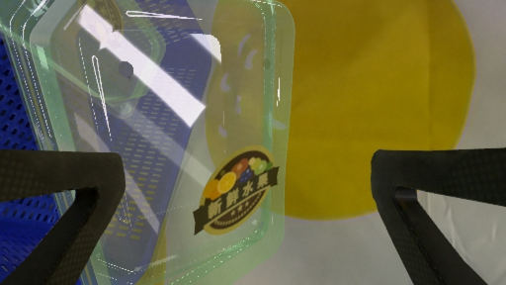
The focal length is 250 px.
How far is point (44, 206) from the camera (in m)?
0.272
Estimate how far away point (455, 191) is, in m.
0.050
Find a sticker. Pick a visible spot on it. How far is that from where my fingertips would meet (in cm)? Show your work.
Where the fingertips would meet: at (247, 168), depth ≈ 8.4 cm
Sticker: at (224, 193), depth ≈ 12.4 cm
Ahead = object depth - fingertip depth = 12.4 - 8.4 = 4.0 cm
Right of the fingertips ≈ -1.2 cm
Down from the fingertips ≈ 1.7 cm
Total distance = sqrt(ahead^2 + right^2 + down^2) = sqrt(4.0^2 + (-1.2)^2 + 1.7^2) = 4.5 cm
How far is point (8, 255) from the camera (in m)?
0.189
